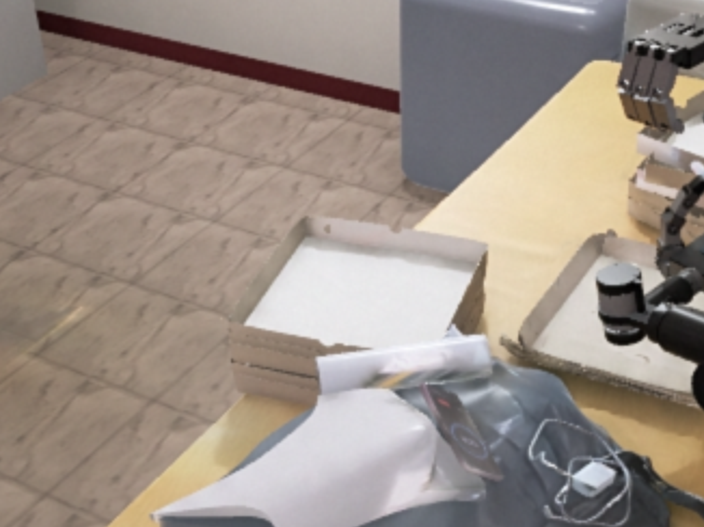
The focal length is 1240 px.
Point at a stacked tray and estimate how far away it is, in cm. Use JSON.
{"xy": [361, 273], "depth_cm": 210.7}
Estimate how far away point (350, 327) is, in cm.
198.2
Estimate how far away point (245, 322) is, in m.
2.000
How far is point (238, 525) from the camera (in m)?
1.603
